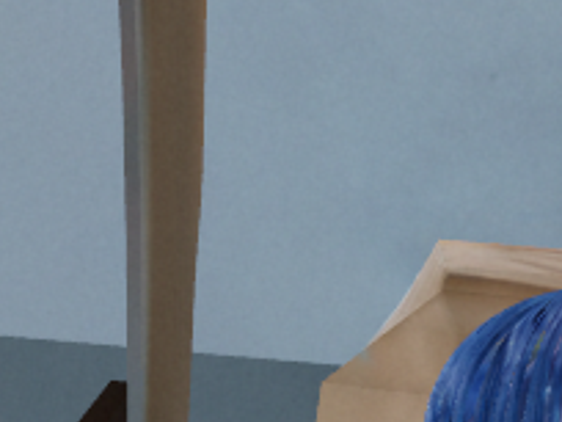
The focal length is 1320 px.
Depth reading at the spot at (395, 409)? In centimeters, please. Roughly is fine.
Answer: 86 cm
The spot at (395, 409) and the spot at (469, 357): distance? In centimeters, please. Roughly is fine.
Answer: 21 cm
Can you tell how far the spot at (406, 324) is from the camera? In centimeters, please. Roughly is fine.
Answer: 84 cm
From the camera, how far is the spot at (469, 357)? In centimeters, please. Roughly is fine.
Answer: 66 cm
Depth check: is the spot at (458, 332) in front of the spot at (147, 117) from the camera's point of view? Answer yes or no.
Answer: no
